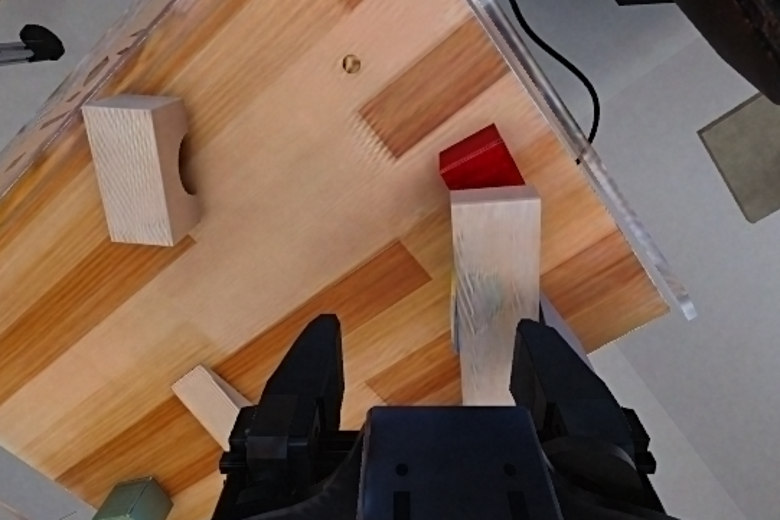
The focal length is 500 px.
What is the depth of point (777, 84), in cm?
39.6
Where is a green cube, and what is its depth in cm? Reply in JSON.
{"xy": [129, 504], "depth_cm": 31.4}
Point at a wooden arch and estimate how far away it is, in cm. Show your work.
Pixel: (137, 187)
Edge pixels: (131, 95), (152, 244)
Size in pixels = √((152 - 131)² + (244 - 95)²) = 150 px
Actual size ≈ 6.5 cm
Depth = focal length · actual size / size in pixels = 500 · 6.5 / 150 = 21.7 cm
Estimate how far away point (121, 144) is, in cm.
20.4
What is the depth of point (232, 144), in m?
0.232
